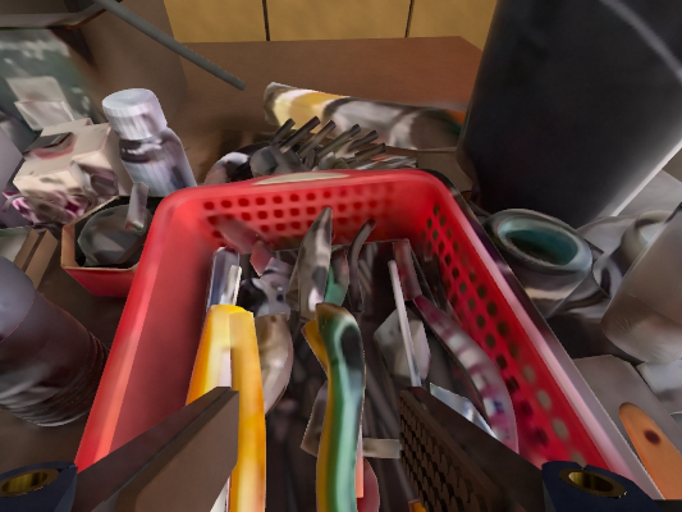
In this picture, how far from the camera is the red open box @ [110, 279]?
(a) 382mm
(b) 226mm
(c) 646mm
-> (b)
dist the red open box @ [110, 279] to the purple handled pliers @ [499, 410]?
(a) 262mm
(b) 139mm
(c) 74mm
(d) 39mm
-> (a)
Not the pixel distance, the real one: how far is point [561, 423] from point [237, 243]?
(a) 230mm
(b) 124mm
(c) 427mm
-> (a)
What depth would a depth sensor at the camera report for the purple handled pliers @ [499, 410]?
(a) 167mm
(b) 264mm
(c) 661mm
(d) 418mm
-> (a)
